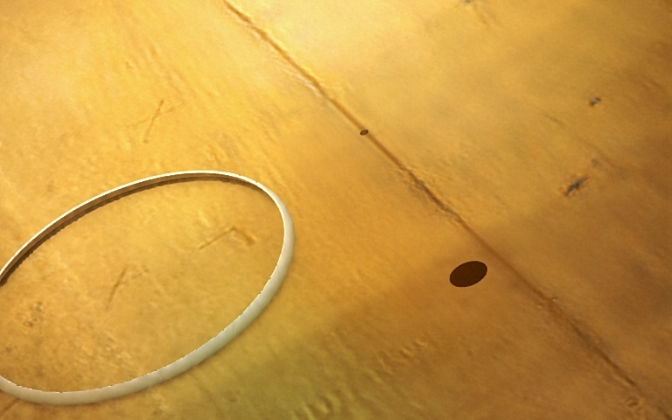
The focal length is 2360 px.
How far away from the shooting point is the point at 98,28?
2.141ft

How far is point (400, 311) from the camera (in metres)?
0.508

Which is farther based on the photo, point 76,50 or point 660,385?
point 76,50

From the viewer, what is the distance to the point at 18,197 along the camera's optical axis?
59.7 cm

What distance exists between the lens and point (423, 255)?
0.520m

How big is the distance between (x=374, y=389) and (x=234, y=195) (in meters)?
0.091

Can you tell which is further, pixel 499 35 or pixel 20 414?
pixel 499 35

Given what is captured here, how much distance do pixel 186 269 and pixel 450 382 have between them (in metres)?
0.089

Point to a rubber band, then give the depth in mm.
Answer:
[282, 262], 532 mm

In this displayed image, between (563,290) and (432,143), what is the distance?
0.072 m

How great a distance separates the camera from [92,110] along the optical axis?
0.618 m

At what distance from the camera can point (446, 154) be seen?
1.798ft

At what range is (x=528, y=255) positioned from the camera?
1.667 ft

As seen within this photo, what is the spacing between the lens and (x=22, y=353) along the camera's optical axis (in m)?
0.543

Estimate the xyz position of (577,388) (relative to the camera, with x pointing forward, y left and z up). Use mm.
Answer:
(469, -48, -35)

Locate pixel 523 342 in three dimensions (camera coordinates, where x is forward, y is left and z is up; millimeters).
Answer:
(486, -39, -27)

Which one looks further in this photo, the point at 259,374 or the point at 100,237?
the point at 100,237

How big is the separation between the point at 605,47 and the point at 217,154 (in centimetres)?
9.9
